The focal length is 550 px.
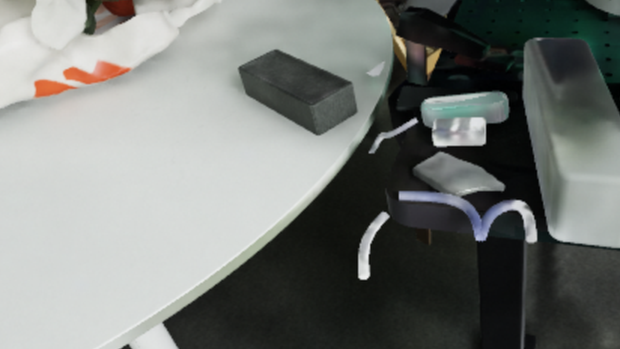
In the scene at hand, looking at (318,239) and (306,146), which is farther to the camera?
(318,239)

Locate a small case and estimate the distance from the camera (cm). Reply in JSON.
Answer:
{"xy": [480, 107], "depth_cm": 39.5}

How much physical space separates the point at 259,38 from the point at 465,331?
1143 millimetres

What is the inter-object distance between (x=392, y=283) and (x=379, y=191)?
0.434m

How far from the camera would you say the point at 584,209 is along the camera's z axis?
0.920 ft

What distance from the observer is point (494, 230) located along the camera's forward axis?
1.123 ft

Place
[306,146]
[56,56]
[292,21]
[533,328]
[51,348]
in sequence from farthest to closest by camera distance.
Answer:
[533,328]
[292,21]
[56,56]
[306,146]
[51,348]

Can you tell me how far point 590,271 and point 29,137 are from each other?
1509 millimetres

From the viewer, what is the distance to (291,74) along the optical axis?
1.698 ft

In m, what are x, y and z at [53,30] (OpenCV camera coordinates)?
(-0.252, -0.144, 0.572)

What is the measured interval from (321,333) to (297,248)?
1.174 ft

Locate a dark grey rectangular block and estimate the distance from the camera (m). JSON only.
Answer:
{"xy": [282, 89], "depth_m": 0.495}

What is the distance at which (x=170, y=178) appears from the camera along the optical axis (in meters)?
0.479

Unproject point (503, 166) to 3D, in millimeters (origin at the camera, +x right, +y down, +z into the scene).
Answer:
(133, -6, 364)

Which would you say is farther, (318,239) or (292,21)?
(318,239)

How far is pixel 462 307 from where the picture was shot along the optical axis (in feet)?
5.152

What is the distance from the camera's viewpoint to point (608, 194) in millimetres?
269

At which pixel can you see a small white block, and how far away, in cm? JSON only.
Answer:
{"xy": [447, 130], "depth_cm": 38.5}

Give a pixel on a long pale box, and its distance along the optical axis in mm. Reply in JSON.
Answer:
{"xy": [608, 173], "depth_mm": 266}

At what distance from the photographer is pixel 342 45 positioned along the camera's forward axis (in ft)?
2.013

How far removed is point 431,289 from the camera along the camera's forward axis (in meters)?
1.645
